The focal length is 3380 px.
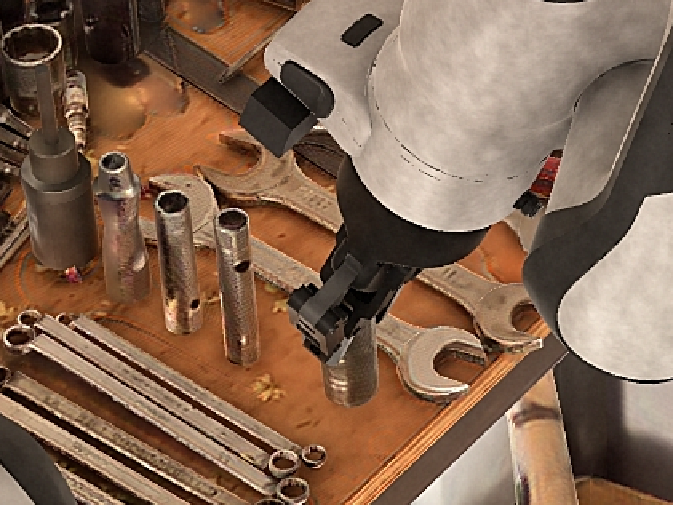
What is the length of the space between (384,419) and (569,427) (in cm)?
105.5

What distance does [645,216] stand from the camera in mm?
1339

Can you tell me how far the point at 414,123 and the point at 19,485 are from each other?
1.903 ft

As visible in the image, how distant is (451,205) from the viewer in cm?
148.9

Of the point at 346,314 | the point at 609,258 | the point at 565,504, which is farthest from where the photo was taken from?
the point at 565,504

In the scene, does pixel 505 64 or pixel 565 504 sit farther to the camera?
pixel 565 504

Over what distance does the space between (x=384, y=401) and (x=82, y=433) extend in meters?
0.154

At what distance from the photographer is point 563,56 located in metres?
1.394

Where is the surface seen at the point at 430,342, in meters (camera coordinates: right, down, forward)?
(0.049, 0.047, 1.743)

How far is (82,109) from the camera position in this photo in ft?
6.145

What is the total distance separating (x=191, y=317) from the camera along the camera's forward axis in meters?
1.756

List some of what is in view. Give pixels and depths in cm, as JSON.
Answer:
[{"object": "silver open end wrench", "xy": [418, 347], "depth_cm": 174.1}, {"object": "ring wrench", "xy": [173, 381], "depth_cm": 172.9}]

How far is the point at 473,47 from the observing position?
4.586 ft

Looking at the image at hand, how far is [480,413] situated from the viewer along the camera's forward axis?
69.51 inches

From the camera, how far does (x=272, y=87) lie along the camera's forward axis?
1525 mm

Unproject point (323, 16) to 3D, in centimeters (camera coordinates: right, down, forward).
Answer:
(-0.6, -10.6, 152.0)

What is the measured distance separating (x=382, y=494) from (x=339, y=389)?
0.067 m

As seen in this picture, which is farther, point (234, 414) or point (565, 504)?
point (565, 504)
